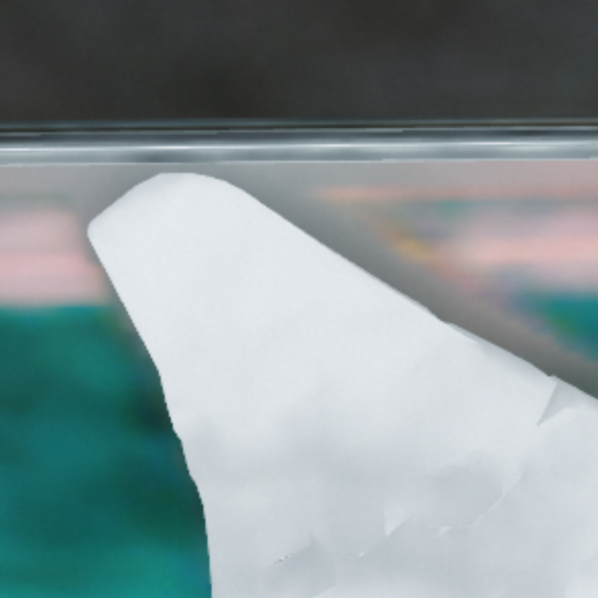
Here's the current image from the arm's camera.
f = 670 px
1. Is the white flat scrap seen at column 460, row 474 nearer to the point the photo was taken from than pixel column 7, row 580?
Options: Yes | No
Yes
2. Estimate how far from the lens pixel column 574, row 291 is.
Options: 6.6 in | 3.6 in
3.6 in
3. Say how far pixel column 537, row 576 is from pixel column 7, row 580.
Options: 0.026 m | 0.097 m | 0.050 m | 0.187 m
0.097 m
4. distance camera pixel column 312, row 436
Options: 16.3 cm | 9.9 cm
9.9 cm
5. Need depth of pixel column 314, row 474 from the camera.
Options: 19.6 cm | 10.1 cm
10.1 cm
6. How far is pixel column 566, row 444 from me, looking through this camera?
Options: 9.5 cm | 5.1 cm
9.5 cm
